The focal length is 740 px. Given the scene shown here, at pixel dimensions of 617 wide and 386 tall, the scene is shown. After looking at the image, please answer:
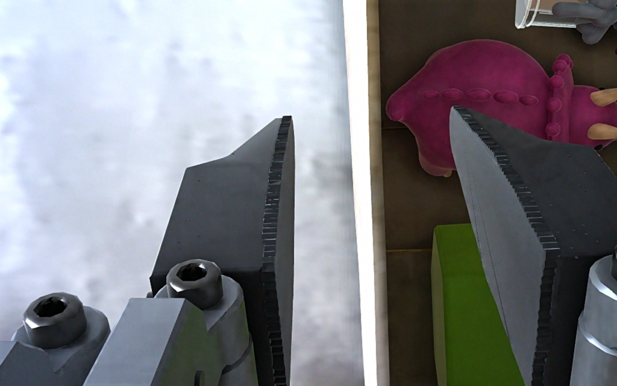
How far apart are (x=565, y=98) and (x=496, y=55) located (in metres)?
0.022

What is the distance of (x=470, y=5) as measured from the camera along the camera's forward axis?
0.749 feet

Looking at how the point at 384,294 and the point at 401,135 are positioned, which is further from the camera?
the point at 401,135

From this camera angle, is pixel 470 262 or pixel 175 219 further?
pixel 470 262

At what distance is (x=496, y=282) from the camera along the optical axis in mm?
102

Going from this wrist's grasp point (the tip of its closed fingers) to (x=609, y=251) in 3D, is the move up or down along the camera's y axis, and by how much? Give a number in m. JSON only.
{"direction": "down", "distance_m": 0.018}

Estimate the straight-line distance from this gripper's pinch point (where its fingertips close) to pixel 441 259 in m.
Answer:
0.065

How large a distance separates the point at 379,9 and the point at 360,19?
66 millimetres

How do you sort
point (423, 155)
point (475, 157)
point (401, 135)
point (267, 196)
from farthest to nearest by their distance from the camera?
point (401, 135) > point (423, 155) > point (475, 157) > point (267, 196)

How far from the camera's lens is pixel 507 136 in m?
0.108

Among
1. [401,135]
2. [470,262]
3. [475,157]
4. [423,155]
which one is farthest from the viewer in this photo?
[401,135]

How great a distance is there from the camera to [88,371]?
2.65 inches

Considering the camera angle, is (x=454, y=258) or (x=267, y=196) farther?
(x=454, y=258)

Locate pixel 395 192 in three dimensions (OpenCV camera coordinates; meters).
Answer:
(0.028, 0.000, 0.232)

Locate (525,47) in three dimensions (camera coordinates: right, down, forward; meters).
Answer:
(0.066, -0.044, 0.226)

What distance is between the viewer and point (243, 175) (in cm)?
9.8

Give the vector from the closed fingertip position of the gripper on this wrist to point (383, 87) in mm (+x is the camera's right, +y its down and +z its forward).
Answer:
(12, -20, 91)

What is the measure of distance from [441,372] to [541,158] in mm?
111

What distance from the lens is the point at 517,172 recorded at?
0.308 ft

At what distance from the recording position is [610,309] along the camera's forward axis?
6.9cm

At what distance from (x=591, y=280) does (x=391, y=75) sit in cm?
16.1

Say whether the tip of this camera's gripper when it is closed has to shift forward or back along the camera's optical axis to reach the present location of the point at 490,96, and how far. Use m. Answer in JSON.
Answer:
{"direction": "forward", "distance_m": 0.057}

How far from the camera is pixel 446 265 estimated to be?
7.31 inches

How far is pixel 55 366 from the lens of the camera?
65mm

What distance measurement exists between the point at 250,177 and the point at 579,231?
0.137ft

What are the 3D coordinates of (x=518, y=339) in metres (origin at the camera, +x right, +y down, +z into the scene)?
(0.026, 0.018, 0.091)
